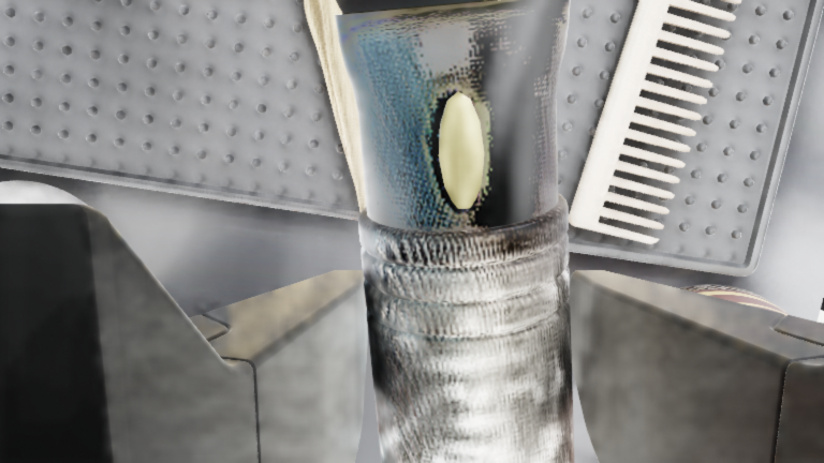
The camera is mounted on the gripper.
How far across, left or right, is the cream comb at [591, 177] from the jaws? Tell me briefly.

4.7 centimetres right, more or less.

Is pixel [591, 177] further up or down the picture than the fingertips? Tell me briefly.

Pixel [591, 177] is further up in the picture.

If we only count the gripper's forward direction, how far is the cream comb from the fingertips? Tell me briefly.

Estimated 13.4 centimetres.

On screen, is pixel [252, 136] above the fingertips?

Yes.

